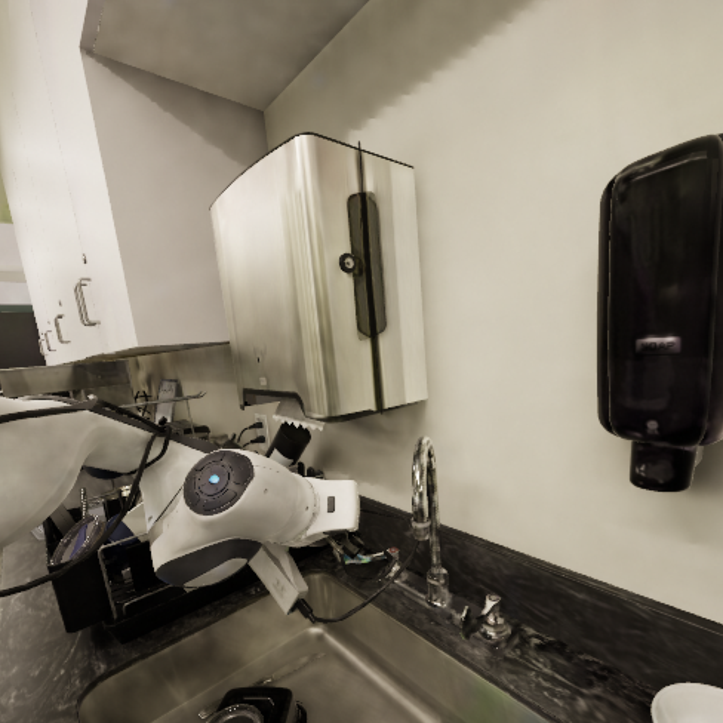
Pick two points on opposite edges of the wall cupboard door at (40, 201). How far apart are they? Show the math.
True size ~ 100.4 cm
Opposite edges: (10, 78), (79, 359)
Size in pixels = sqrt((79 - 10)**2 + (359 - 78)**2) = 289 px
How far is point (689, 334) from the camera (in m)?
0.312
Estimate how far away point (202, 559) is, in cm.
41.1
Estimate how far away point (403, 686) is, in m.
0.649
